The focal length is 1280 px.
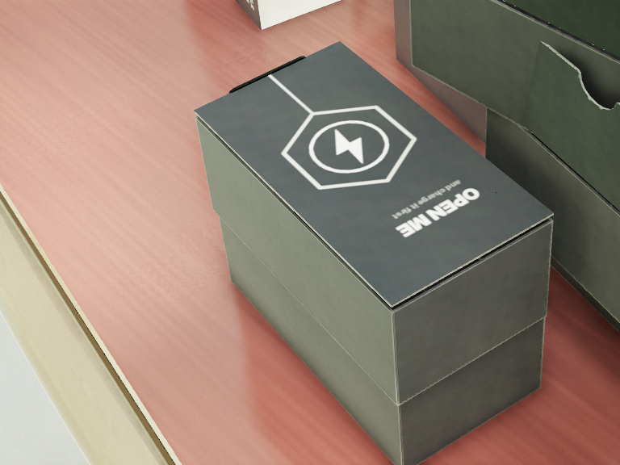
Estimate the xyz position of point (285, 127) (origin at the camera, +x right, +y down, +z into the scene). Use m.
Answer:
(-0.013, -0.054, 0.657)

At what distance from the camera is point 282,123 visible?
2.163ft

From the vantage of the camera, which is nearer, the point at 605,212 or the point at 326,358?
the point at 605,212

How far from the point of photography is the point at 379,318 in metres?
0.583

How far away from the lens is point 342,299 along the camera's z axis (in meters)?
0.612

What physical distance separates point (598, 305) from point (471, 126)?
177mm

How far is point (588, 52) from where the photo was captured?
581mm

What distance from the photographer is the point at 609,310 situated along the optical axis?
2.112 feet

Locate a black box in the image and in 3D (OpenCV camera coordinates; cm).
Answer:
(346, 242), at (1.7, 0.5, 59.4)

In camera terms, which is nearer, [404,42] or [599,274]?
[599,274]

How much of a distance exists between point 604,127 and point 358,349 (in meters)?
0.158

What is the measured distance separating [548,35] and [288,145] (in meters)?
0.141

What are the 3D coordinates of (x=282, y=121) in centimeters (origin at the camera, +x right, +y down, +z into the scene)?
(-1.4, -5.7, 66.0)

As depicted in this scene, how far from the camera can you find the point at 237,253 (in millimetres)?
740

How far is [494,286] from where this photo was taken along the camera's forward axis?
1.978 ft

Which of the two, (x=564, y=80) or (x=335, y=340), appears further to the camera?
(x=335, y=340)

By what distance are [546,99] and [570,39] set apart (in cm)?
3.9

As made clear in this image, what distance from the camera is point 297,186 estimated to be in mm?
624
